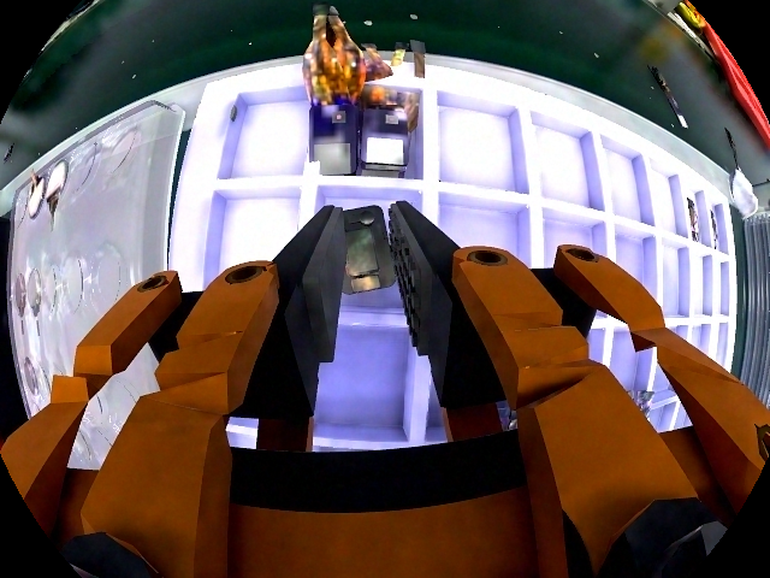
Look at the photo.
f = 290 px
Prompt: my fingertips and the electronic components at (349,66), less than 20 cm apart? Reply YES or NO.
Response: YES

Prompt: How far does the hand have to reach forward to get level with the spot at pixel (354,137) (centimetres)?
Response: Looks like 3.5 cm.

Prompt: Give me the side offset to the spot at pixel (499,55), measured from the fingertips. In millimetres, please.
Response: Something like 97 mm right.

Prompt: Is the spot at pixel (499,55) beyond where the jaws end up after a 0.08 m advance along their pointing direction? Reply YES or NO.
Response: YES

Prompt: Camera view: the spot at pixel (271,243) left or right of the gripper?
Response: My answer: left.

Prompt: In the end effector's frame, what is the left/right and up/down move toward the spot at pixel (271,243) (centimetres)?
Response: Move 4.7 cm left and 1.1 cm down.

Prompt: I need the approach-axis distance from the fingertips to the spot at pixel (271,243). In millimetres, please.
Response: It's 25 mm.

